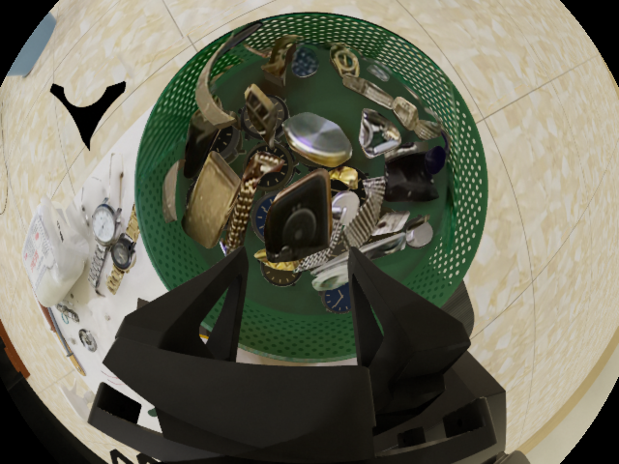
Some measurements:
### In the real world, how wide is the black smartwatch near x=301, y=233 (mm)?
41 mm.

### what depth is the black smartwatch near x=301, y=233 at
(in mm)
146 mm.

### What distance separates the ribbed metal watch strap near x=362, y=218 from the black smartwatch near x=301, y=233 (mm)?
46 mm.

